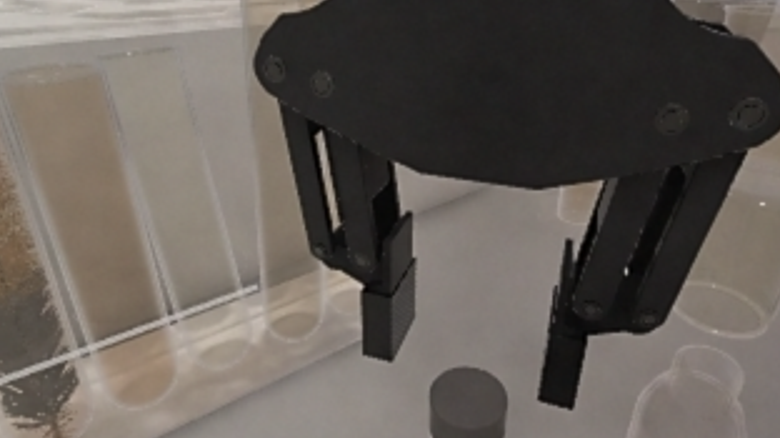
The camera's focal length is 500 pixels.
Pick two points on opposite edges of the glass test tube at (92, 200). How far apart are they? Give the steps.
Actual size ≈ 9.8 cm
Edge pixels: (46, 63), (131, 317)
Size in the image = √((131 - 46)² + (317 - 63)²) = 268 px
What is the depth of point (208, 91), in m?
0.261
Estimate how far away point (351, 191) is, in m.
0.106
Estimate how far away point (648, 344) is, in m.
0.265
